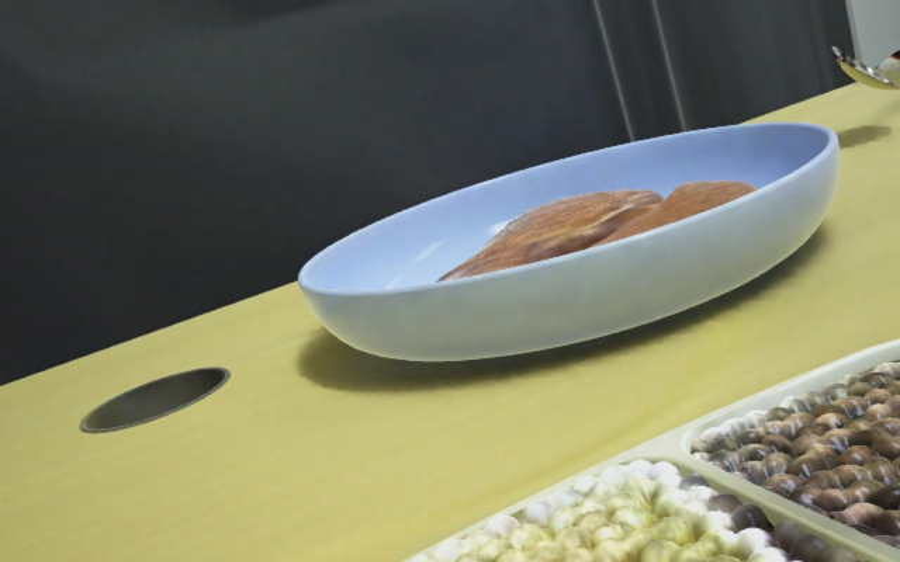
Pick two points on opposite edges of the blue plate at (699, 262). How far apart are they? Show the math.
Actual size ≈ 18.0 cm
Edges: (314, 314), (837, 183)
Size in the image = √((837 − 314)² + (314 − 183)²) = 539 px
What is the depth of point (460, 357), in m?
0.336
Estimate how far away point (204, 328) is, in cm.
53.4
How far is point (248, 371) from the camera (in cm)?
42.2
